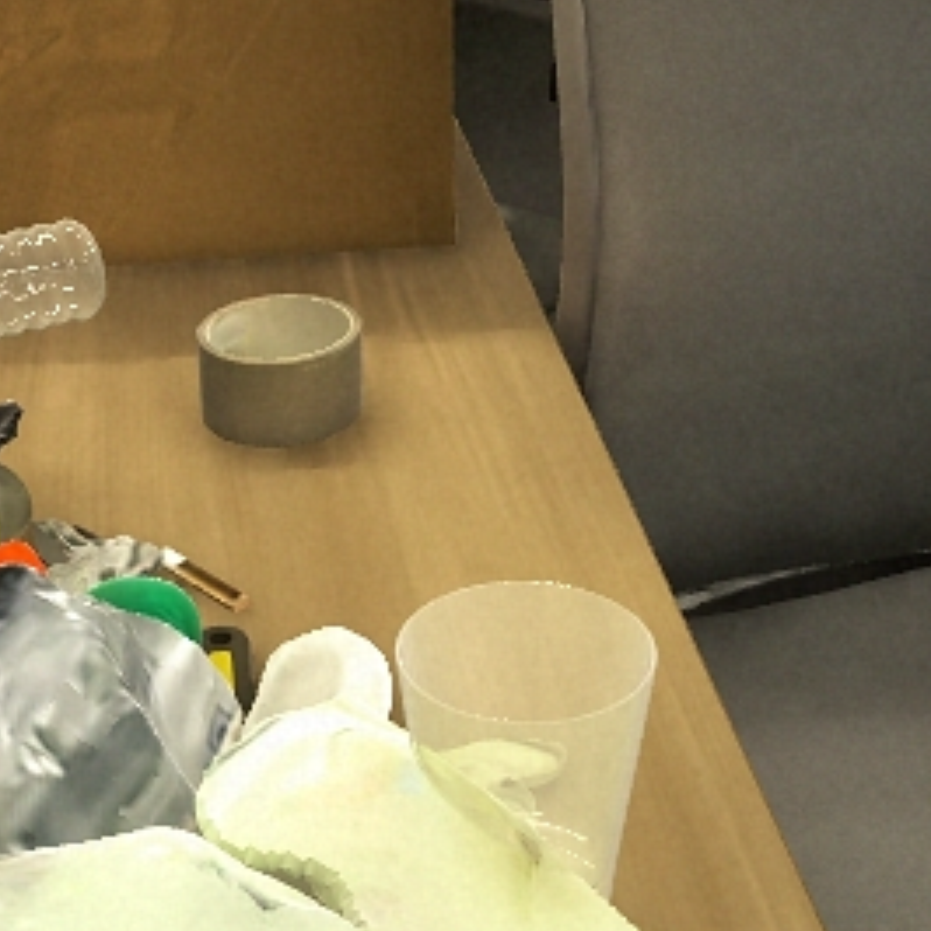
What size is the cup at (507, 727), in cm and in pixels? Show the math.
Actual size ≈ 8.1 cm
Edge pixels: (403, 707), (640, 754)
Size in the image = √((640 − 403)² + (754 − 707)²) = 242 px
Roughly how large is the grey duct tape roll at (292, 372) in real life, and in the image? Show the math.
Actual size ≈ 8.4 cm
Edge pixels: (200, 371), (363, 371)
Size in the image = 363 − 200 = 163 px
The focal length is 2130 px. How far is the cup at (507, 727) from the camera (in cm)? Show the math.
Depth = focal length × actual size / size in the image = 2130 × 8.1 / 242 = 71.3 cm
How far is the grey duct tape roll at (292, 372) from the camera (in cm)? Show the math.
Depth = focal length × actual size / size in the image = 2130 × 8.4 / 163 = 109.8 cm
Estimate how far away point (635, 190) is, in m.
1.152
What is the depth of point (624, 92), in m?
1.147
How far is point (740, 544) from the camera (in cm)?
131.4
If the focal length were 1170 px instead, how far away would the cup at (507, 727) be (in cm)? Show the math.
Depth = focal length × actual size / size in the image = 1170 × 8.1 / 242 = 39.2 cm
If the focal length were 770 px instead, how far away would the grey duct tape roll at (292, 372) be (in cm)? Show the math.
Depth = focal length × actual size / size in the image = 770 × 8.4 / 163 = 39.7 cm
